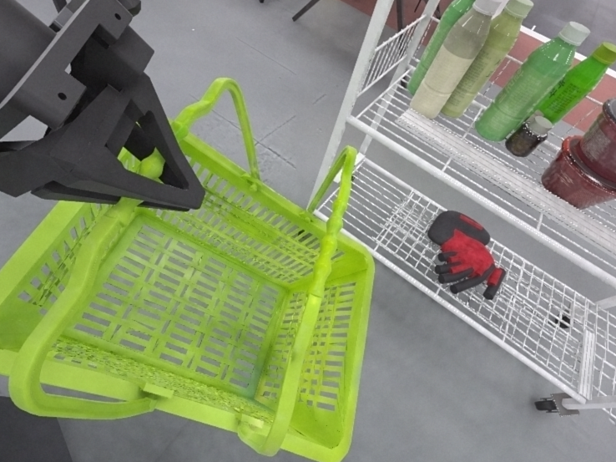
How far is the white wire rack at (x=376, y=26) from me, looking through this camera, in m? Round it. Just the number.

0.38

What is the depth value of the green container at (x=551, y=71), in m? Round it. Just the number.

0.43

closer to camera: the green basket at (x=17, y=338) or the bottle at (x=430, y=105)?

green basket

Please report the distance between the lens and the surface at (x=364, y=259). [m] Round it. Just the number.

0.44

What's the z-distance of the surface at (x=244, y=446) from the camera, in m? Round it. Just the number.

0.55

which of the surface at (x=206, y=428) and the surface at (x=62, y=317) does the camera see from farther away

surface at (x=206, y=428)

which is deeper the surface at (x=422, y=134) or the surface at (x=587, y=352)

surface at (x=587, y=352)

